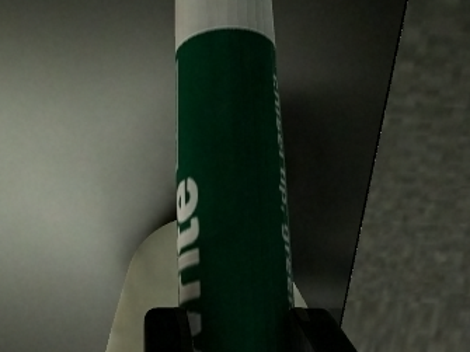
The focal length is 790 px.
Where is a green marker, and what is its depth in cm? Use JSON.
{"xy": [236, 305], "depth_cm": 12.1}
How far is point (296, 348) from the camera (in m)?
0.118
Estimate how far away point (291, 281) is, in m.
0.127
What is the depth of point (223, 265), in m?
0.123
